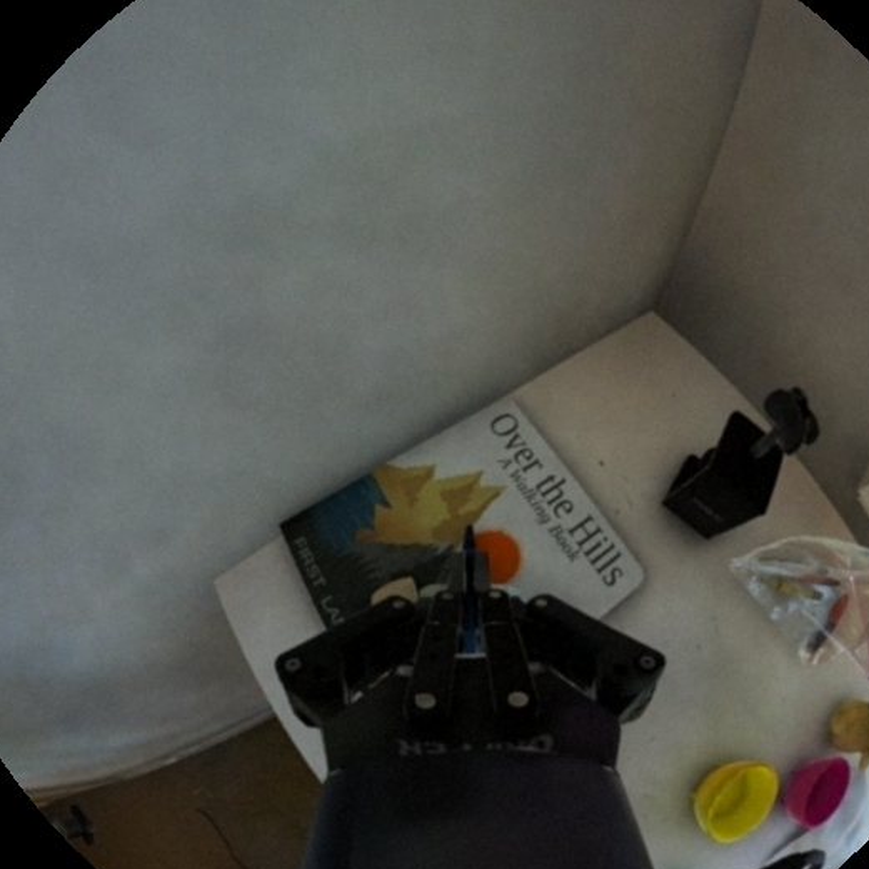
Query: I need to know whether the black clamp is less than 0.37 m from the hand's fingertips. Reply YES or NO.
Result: YES
